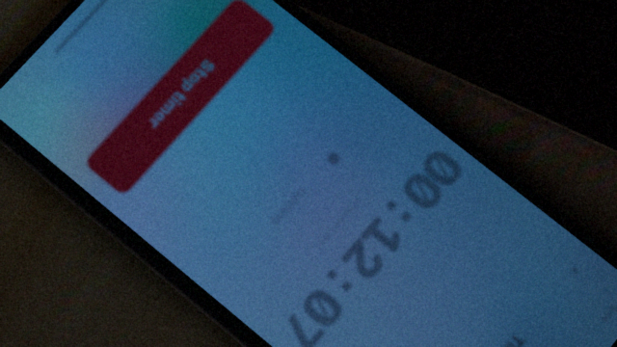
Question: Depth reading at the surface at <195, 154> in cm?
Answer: 40.7

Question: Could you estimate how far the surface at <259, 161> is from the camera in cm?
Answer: 40.6

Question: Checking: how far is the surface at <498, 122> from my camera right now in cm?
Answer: 42.0

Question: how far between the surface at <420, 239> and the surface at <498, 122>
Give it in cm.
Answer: 4.1

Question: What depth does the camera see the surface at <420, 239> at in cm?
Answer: 40.0

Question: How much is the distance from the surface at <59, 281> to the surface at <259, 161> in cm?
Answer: 5.8

